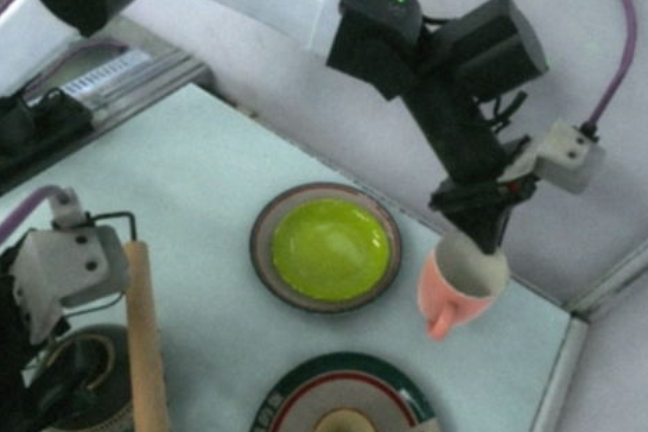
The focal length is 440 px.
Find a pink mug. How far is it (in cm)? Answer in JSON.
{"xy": [450, 264], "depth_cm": 52.8}
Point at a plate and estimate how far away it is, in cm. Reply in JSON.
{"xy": [269, 227], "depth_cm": 59.1}
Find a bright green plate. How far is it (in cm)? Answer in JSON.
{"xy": [336, 236], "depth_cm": 60.3}
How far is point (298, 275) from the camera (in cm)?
55.7
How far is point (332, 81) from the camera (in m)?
0.642
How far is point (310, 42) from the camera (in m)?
0.355
